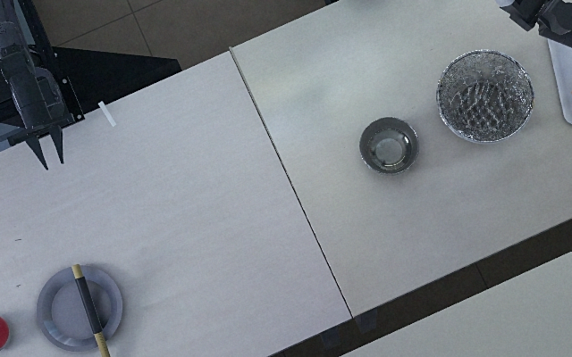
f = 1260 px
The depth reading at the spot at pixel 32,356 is 2.9 meters.
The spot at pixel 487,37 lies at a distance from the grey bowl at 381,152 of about 0.4 meters.
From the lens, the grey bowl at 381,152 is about 2.9 meters away.
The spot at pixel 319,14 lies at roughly 3.0 meters from the camera.
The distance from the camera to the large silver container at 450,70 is 2.9 meters.
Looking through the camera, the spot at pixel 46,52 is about 3.0 meters away.
